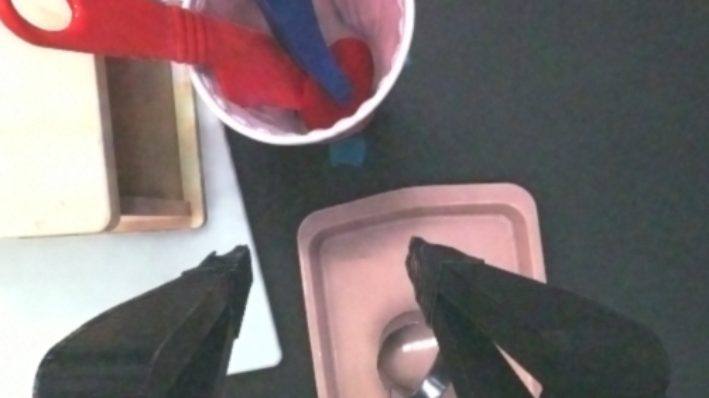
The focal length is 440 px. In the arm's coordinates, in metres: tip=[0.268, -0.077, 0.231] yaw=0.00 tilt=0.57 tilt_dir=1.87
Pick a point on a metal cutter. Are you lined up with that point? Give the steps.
Metal cutter: pixel (434, 384)
Spot straight below the gripper: (357, 232)
Gap right in the picture ~ 0.042 m
Gap up in the picture ~ -0.074 m
Picture right, in the arm's axes = (cos(yaw), sin(yaw)) = (cos(0.00), sin(0.00)) = (1.000, 0.000)
Picture up, in the arm's axes = (-sin(yaw), cos(yaw)) = (0.000, 1.000)
Move = gap right * picture right + gap up * picture up = 0.042 * (1.000, 0.000) + (-0.074) * (0.000, 1.000) = (0.042, -0.074) m
Goal = tip + move = (0.268, -0.077) + (0.042, -0.074) = (0.310, -0.151) m
Distance to move = sqrt(0.042**2 + (-0.074)**2) = 0.085 m
Lined up (within 0.02 m)? 0.085 >= 0.02, so no
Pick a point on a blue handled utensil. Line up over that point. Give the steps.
Blue handled utensil: pixel (335, 99)
Spot straight below the gripper: (357, 232)
Gap right in the picture ~ -0.010 m
Gap up in the picture ~ 0.079 m
Picture right, in the arm's axes = (cos(yaw), sin(yaw)) = (cos(0.00), sin(0.00)) = (1.000, 0.000)
Picture up, in the arm's axes = (-sin(yaw), cos(yaw)) = (0.000, 1.000)
Move = gap right * picture right + gap up * picture up = -0.010 * (1.000, 0.000) + 0.079 * (0.000, 1.000) = (-0.010, 0.079) m
Goal = tip + move = (0.268, -0.077) + (-0.010, 0.079) = (0.258, 0.002) m
Distance to move = sqrt((-0.010)**2 + 0.079**2) = 0.080 m
Lined up before moving (within 0.02 m)? 0.080 >= 0.02, so no
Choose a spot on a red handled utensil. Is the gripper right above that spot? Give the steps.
Red handled utensil: pixel (236, 54)
Spot straight below the gripper: (357, 232)
Gap right in the picture ~ -0.049 m
Gap up in the picture ~ 0.088 m
Picture right, in the arm's axes = (cos(yaw), sin(yaw)) = (cos(0.00), sin(0.00)) = (1.000, 0.000)
Picture up, in the arm's axes = (-sin(yaw), cos(yaw)) = (0.000, 1.000)
Move = gap right * picture right + gap up * picture up = -0.049 * (1.000, 0.000) + 0.088 * (0.000, 1.000) = (-0.049, 0.088) m
Goal = tip + move = (0.268, -0.077) + (-0.049, 0.088) = (0.219, 0.011) m
Distance to move = sqrt((-0.049)**2 + 0.088**2) = 0.101 m
Lined up (within 0.02 m)? 0.101 >= 0.02, so no
